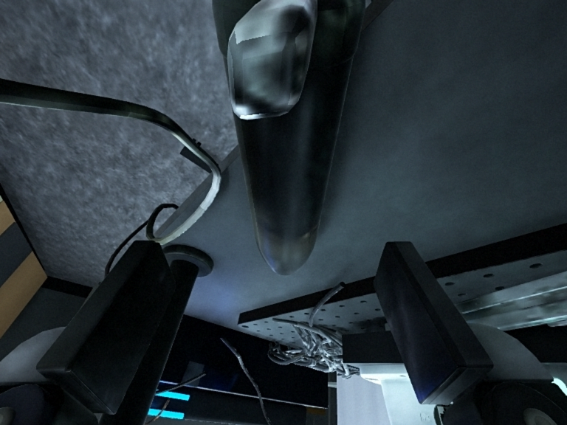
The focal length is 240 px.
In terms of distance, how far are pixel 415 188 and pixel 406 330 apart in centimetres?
9.6

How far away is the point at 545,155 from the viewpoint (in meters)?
0.111

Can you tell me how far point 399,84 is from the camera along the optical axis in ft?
0.312

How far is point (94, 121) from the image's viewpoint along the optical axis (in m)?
1.161

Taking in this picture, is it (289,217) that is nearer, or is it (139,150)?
(289,217)

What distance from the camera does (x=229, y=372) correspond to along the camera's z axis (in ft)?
1.329

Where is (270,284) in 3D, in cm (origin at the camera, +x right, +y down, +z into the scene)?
(-1.4, 8.0, 26.3)

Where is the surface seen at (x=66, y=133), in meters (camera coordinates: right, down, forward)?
(-1.137, -0.412, 1.243)

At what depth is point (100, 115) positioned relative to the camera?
113.0 cm

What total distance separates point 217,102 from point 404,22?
3.494 ft

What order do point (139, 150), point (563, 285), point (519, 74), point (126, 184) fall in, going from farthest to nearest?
point (126, 184), point (139, 150), point (563, 285), point (519, 74)

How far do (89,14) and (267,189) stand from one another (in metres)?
1.189

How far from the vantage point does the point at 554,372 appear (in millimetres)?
156

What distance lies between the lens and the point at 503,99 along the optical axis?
0.312 feet

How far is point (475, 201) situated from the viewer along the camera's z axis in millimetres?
138

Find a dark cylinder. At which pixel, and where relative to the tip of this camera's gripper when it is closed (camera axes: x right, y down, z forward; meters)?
(275, 45), offset (0.001, -0.041, -0.046)

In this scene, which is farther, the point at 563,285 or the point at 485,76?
the point at 563,285

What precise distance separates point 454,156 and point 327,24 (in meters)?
0.099
